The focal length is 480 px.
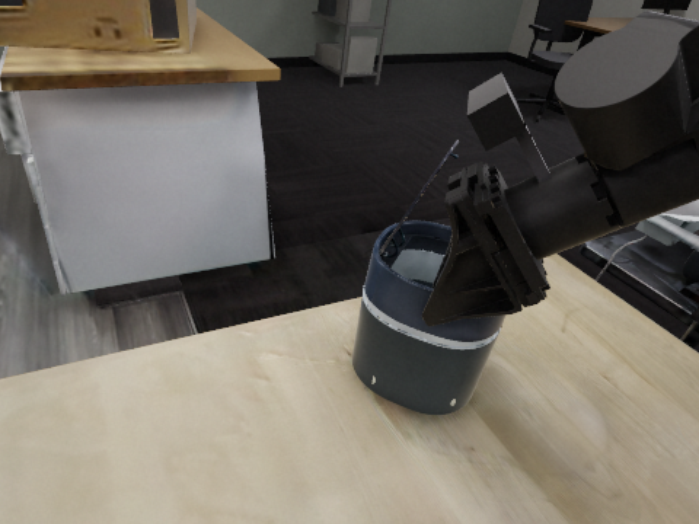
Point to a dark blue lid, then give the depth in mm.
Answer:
(382, 277), 426 mm

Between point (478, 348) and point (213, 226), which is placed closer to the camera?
point (478, 348)

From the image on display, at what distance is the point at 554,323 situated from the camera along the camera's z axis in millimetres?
628

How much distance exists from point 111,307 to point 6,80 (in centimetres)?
84.9

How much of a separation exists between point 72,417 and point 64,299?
5.151 feet

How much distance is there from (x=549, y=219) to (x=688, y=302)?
21.90 inches

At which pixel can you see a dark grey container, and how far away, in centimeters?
[428, 373], 44.6 centimeters

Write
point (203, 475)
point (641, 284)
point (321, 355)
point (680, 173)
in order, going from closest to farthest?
point (680, 173) → point (203, 475) → point (321, 355) → point (641, 284)

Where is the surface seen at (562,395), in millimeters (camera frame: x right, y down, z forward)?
(223, 141, 530)

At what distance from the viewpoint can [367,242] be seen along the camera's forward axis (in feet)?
7.72

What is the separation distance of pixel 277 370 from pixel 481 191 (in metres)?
0.28

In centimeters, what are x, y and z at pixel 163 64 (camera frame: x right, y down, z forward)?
(-59.1, -62.7, 147.3)

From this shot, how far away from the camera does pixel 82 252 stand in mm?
1589

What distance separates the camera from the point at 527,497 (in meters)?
0.43

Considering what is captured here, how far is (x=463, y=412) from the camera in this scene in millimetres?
491

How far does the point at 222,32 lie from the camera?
6.445ft

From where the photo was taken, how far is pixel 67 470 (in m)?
0.38

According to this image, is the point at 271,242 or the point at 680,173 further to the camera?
the point at 271,242

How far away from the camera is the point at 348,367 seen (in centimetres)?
51.8
